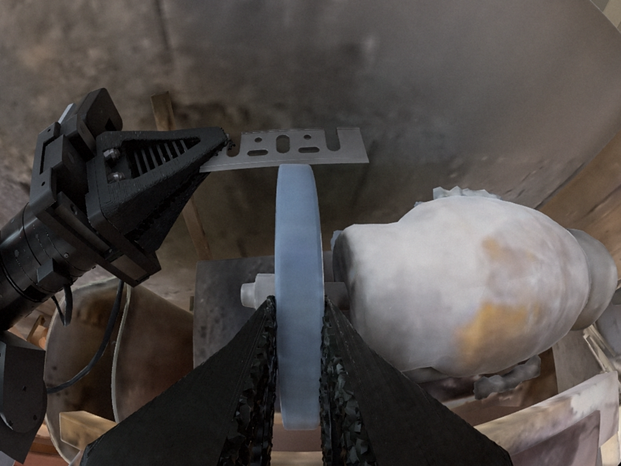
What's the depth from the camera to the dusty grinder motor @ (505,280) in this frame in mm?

96 millimeters.

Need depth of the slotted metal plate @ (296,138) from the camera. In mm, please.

156 millimeters.

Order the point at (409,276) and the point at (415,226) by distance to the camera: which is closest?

The point at (409,276).

